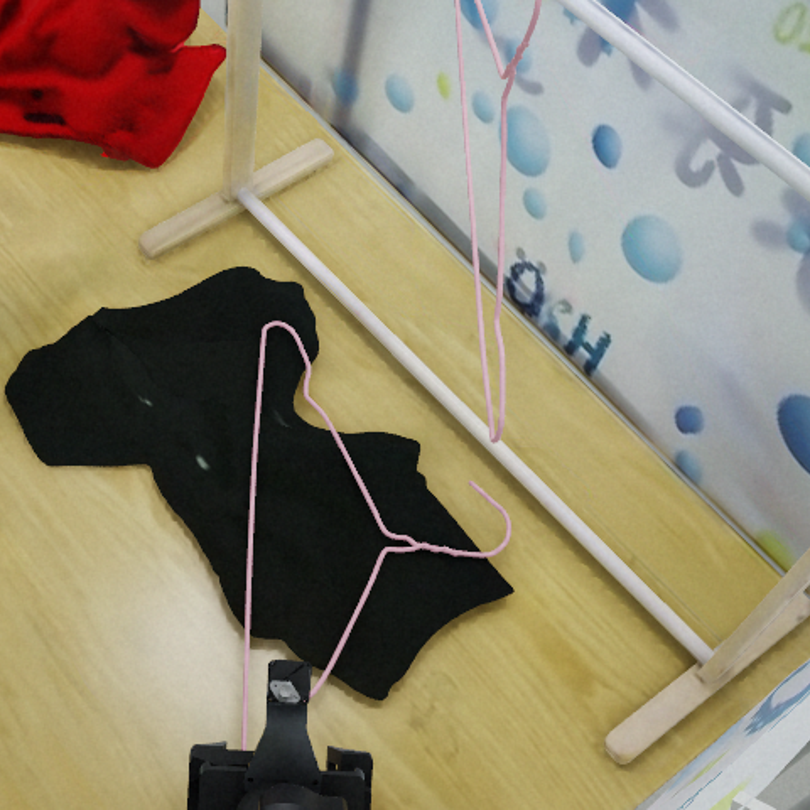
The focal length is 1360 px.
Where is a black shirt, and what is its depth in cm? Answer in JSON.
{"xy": [184, 356], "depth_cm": 113.4}
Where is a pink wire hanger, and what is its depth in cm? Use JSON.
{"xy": [496, 437], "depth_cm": 86.6}
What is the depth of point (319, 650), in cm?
101.3
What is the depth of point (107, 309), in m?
1.15
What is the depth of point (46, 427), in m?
1.11
